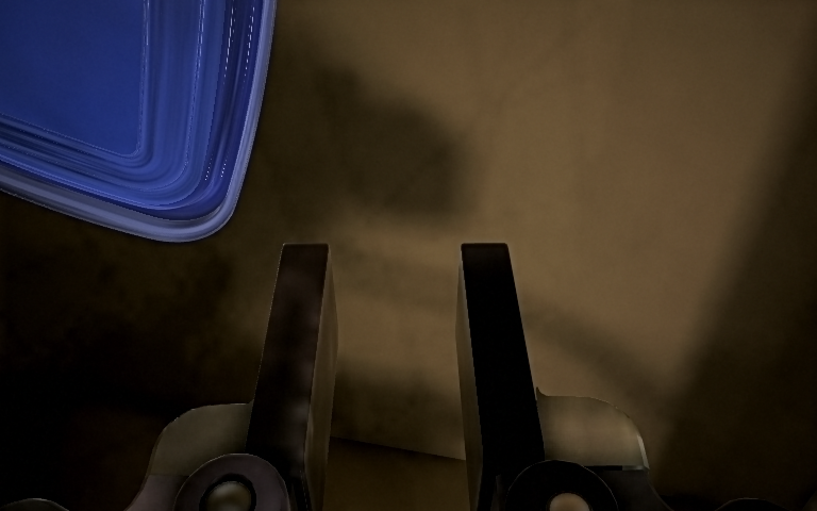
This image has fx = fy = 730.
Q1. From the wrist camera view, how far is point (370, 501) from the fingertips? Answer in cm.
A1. Around 20.5 cm, I'd say.

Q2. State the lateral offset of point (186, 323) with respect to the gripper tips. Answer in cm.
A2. Probably 8.6 cm left.

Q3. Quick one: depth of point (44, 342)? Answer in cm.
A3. Maybe 31.6 cm.

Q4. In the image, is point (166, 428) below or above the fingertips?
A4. In the image, point (166, 428) is below the fingertips.

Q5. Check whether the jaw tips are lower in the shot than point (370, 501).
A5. No.

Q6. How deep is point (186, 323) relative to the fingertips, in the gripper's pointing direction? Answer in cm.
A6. 10.9 cm more.

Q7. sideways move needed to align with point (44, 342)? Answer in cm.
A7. Should be 15.8 cm left.

